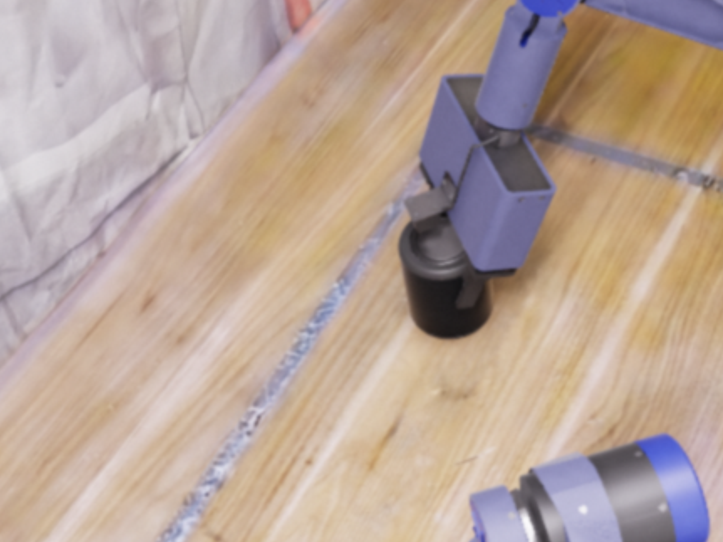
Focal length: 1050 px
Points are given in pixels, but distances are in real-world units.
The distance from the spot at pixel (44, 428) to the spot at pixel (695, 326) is 609 mm.
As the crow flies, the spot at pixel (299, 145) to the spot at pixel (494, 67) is 414 mm.
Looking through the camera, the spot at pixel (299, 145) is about 1169 mm away.
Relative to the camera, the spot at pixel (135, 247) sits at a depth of 1111 mm.
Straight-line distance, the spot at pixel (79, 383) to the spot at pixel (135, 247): 170 mm.
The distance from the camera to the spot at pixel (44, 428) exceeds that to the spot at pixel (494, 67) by 195 mm.
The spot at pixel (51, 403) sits 1002 mm from the camera.
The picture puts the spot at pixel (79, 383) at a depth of 1012 mm.
